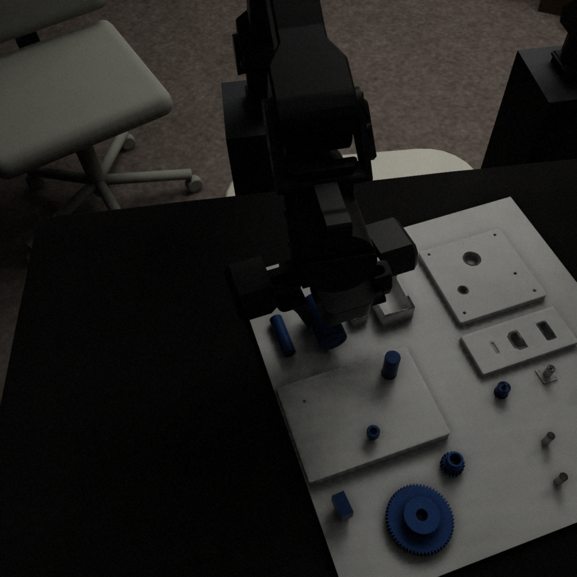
distance from camera to the thin blue cylinder at (289, 348)? Tell me briefly.

Estimated at 63.7 cm.

Is it more than 30 cm from the camera to the small blue gear at (446, 464)? Yes or no?

Yes

Distance of the surface at (212, 477) from the lens? Tell me briefly.

58.1 cm, roughly.

How much further from the lens than the blue rectangular block at (345, 506) is the chair at (88, 103)? Answer in a sentence.

I'd say 88.9 cm.

